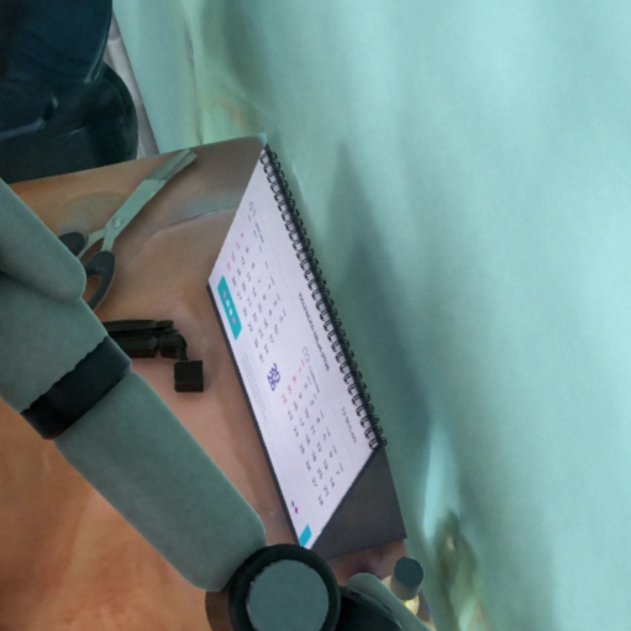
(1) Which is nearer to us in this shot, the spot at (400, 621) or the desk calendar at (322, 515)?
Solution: spot at (400, 621)
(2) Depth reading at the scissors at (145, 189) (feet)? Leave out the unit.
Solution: 4.6
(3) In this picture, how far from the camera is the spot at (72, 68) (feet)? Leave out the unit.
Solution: 4.8
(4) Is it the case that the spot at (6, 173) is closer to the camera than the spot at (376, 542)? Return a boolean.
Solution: False
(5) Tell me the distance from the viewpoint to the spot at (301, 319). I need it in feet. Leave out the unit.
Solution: 4.0
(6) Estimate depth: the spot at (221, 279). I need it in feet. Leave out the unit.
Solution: 4.4
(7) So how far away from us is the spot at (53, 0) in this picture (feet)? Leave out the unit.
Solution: 4.7
